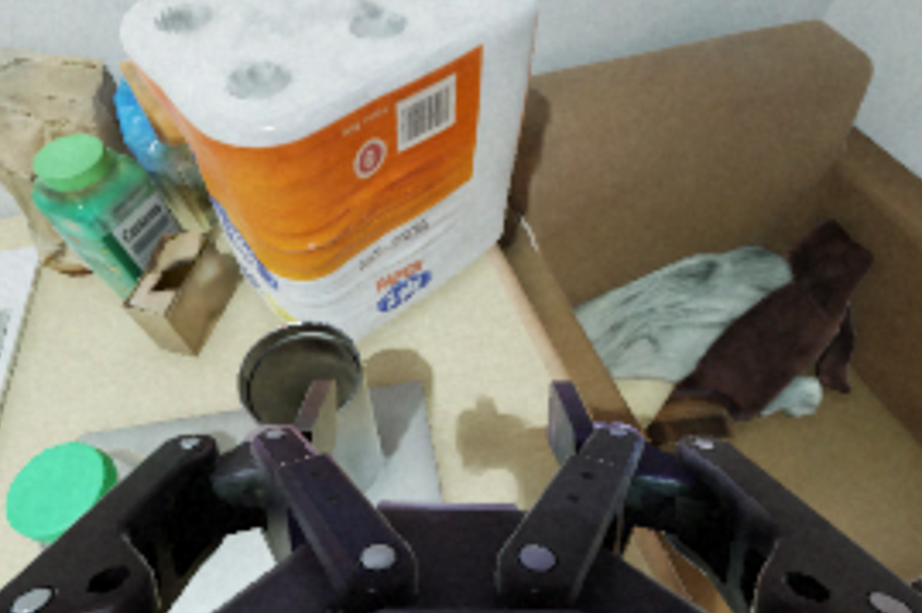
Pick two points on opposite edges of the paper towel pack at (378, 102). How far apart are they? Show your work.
Physical size: about 31.4 cm
Edges: (209, 192), (537, 18)
Apparent size = sqrt((537 - 209)^2 + (192 - 18)^2) = 371 px
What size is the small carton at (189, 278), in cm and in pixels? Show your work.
Physical size: about 12.5 cm
Edges: (154, 340), (212, 239)
Apparent size = sqrt((212 - 154)^2 + (340 - 239)^2) = 116 px
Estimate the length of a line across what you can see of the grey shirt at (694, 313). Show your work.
Physical size: about 14.8 cm
Edges: (669, 264), (710, 345)
Apparent size = sqrt((710 - 669)^2 + (345 - 264)^2) = 91 px
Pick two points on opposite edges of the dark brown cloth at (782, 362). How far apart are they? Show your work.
Physical size: about 36.4 cm
Edges: (733, 421), (873, 254)
Apparent size = sqrt((873 - 733)^2 + (421 - 254)^2) = 218 px
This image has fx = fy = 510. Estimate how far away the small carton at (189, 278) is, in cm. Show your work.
Depth = focal length * physical size / apparent size = 510 * 12.5 / 116 = 55.0 cm
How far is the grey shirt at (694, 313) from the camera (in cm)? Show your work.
Depth = focal length * physical size / apparent size = 510 * 14.8 / 91 = 82.9 cm
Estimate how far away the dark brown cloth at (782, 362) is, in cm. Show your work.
Depth = focal length * physical size / apparent size = 510 * 36.4 / 218 = 85.2 cm
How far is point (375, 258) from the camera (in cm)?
50.3
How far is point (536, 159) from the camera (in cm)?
71.6
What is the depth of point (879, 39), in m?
0.825
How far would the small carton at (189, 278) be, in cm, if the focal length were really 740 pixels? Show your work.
Depth = focal length * physical size / apparent size = 740 * 12.5 / 116 = 79.7 cm
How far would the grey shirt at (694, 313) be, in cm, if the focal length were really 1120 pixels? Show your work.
Depth = focal length * physical size / apparent size = 1120 * 14.8 / 91 = 182.2 cm
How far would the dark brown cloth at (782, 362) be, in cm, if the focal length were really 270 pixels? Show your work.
Depth = focal length * physical size / apparent size = 270 * 36.4 / 218 = 45.1 cm
